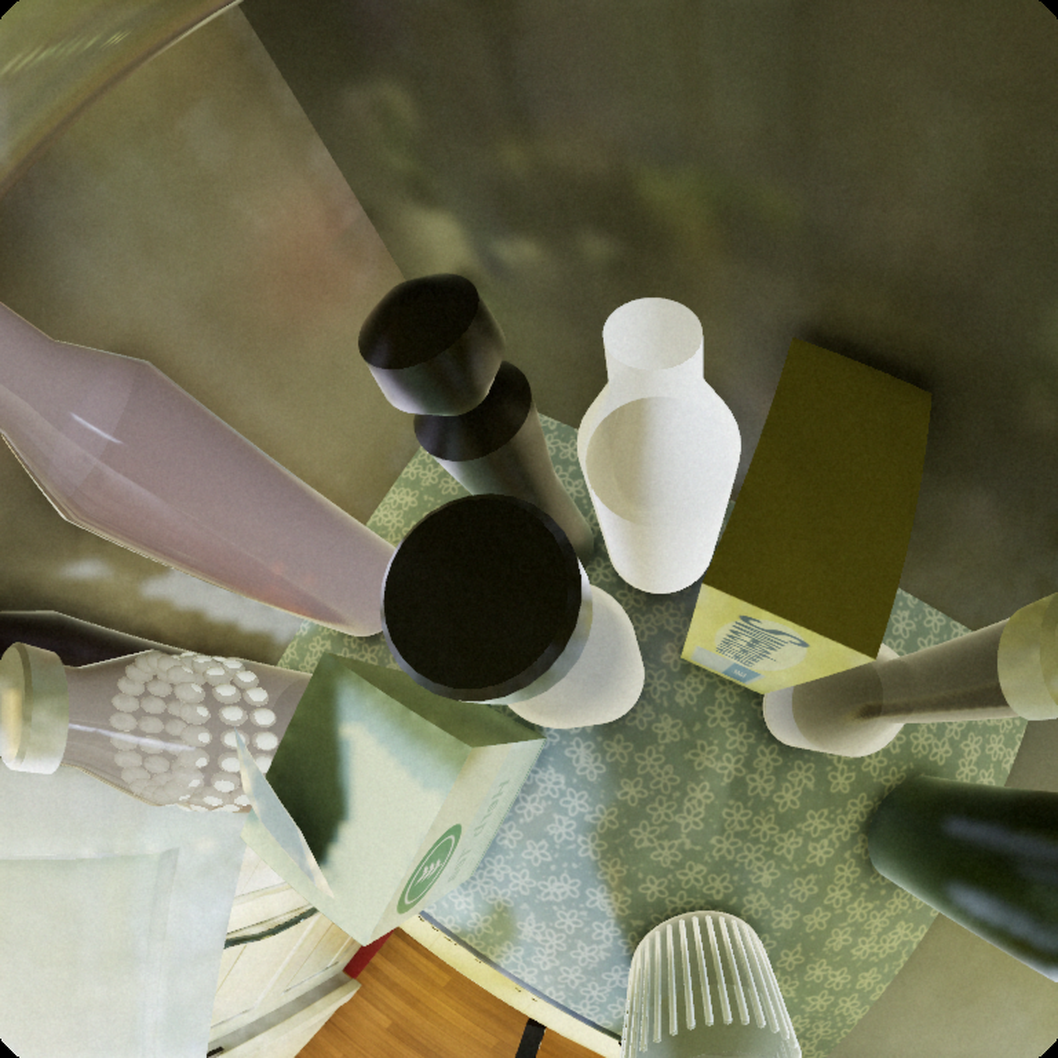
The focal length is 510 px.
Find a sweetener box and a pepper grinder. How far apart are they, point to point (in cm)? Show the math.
Sweetener box: pixel (755, 609), depth ≈ 11.0 cm
Pepper grinder: pixel (415, 340), depth ≈ 11.1 cm
Gap across the image ≈ 10.2 cm
Depth gap = 11.1 - 11.0 = 0.1 cm
Total distance = sqrt(gap across the image^2 + depth gap^2) = sqrt(10.2^2 + 0.1^2) = 10.2 cm
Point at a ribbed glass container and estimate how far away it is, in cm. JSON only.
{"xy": [675, 1007], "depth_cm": 11.3}
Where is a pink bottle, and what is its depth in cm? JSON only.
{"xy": [255, 524], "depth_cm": 17.3}
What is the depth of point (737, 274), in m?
0.133
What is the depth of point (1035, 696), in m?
0.050
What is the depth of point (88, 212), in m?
0.104
